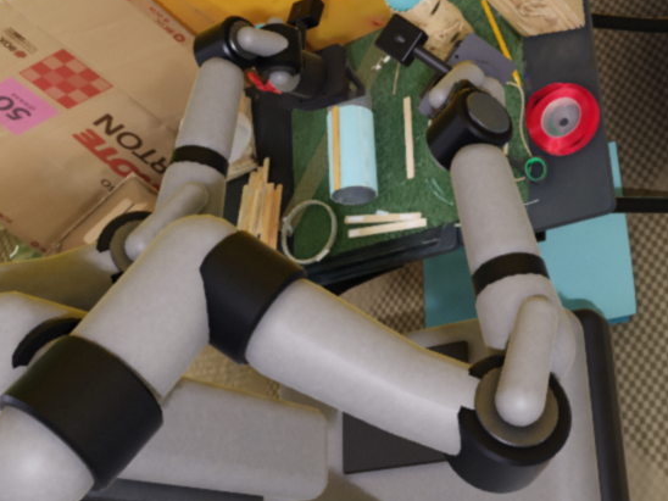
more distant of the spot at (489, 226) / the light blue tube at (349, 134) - The light blue tube at (349, 134)
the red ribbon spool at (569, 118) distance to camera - 123.6 centimeters
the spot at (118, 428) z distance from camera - 67.5 centimeters
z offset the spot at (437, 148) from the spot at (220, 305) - 15.5 centimeters
